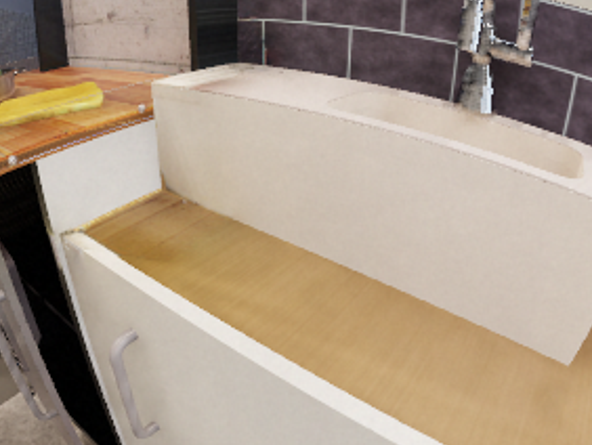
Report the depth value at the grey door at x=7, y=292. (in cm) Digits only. 29.5
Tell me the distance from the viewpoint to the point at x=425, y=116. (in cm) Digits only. 31.9
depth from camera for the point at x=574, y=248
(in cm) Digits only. 20.3
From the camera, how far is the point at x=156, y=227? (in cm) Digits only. 33.1
